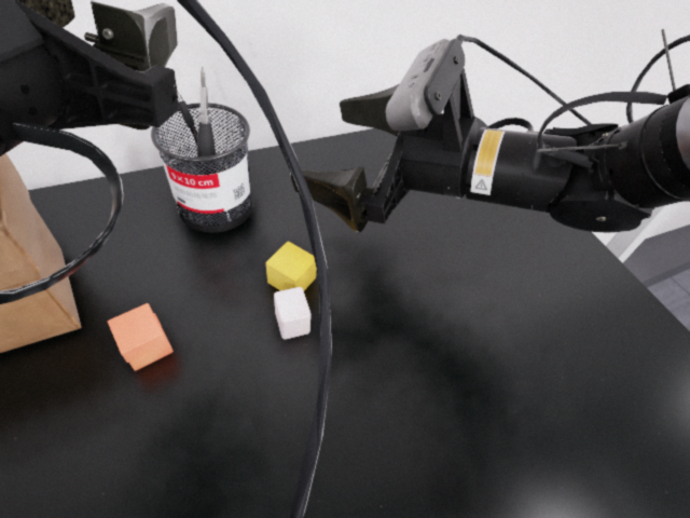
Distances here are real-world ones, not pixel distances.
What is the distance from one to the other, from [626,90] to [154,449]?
37.26 inches

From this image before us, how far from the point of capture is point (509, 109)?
28.92 inches

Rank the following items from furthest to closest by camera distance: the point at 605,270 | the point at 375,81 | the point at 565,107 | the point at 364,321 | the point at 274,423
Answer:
the point at 375,81, the point at 605,270, the point at 364,321, the point at 274,423, the point at 565,107

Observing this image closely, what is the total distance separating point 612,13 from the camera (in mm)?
663

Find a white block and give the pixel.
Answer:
(292,311)

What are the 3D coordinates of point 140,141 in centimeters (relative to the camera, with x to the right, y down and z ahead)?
(-24.3, -13.9, 52.4)

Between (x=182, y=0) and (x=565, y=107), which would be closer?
(x=182, y=0)

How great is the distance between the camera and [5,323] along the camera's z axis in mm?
338

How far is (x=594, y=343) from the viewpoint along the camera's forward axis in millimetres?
420

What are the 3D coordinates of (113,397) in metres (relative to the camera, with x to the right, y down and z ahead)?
(-0.184, 0.110, 0.350)

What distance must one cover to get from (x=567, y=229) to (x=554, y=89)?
34.9 cm

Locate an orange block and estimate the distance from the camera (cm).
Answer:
(140, 335), 35.0 cm

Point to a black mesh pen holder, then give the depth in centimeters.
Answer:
(235, 200), 44.5 centimeters

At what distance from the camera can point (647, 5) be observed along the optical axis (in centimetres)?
67.9

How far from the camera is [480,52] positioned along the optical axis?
2.037 feet

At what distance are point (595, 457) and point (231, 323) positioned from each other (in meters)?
0.324

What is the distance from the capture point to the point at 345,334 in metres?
0.404

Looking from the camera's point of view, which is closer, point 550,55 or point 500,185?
point 500,185

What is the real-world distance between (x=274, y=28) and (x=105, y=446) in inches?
17.12

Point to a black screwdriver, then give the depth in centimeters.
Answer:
(207, 134), 41.4 centimeters

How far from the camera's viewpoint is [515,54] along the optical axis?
2.131 ft
